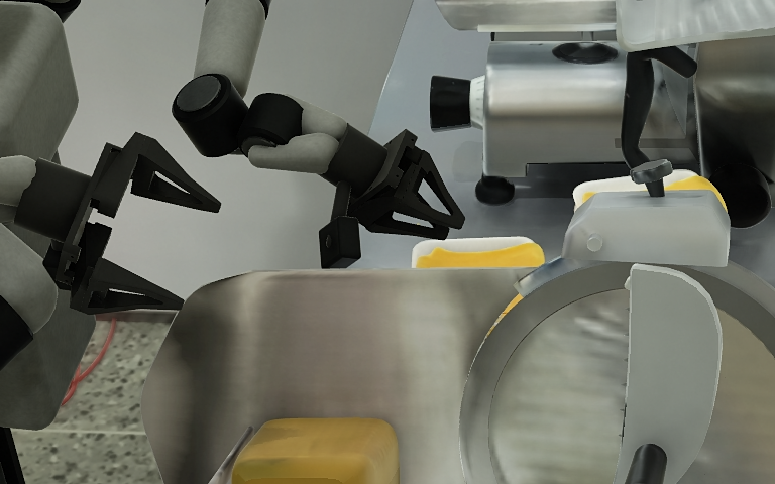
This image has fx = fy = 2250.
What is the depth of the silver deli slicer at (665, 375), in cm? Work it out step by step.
Real span ~ 6.7 cm
Edge pixels: (627, 373), (718, 379)
Apparent span = sqrt((718 - 627)**2 + (379 - 373)**2) = 91 px
Distance = focal length * real span / apparent span = 2250 * 6.7 / 91 = 165.7 cm
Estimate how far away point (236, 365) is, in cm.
191.1
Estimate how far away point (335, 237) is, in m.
2.081
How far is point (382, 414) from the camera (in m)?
1.893
